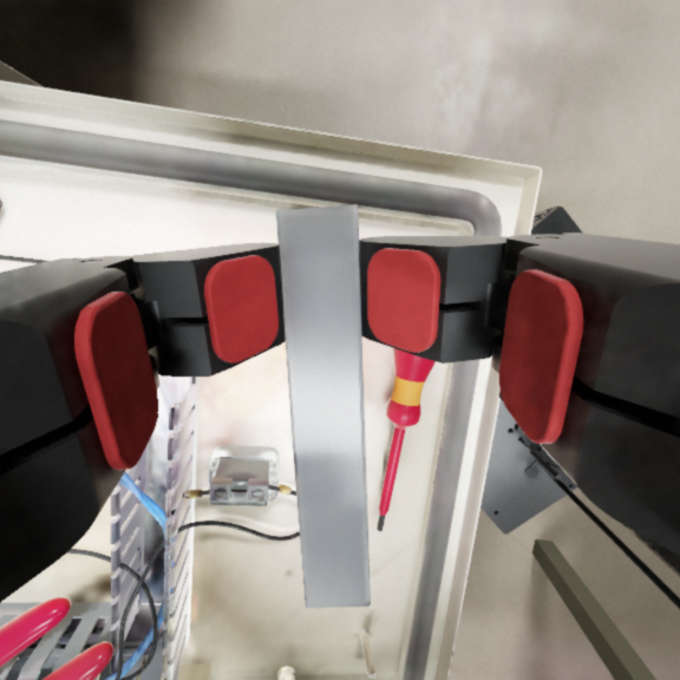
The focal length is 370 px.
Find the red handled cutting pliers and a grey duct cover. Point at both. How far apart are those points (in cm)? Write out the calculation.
Red handled cutting pliers: at (8, 636), depth ≈ 16.5 cm
Grey duct cover: at (332, 368), depth ≈ 15.0 cm
Difference in the image plane ≈ 18.9 cm
Depth difference = 16.5 - 15.0 = 1.5 cm
Total distance = √(difference in the image plane² + depth difference²) = √(18.9² + 1.5²) = 19.0 cm
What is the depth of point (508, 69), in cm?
102.6
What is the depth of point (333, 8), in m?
1.030
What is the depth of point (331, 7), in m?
1.030
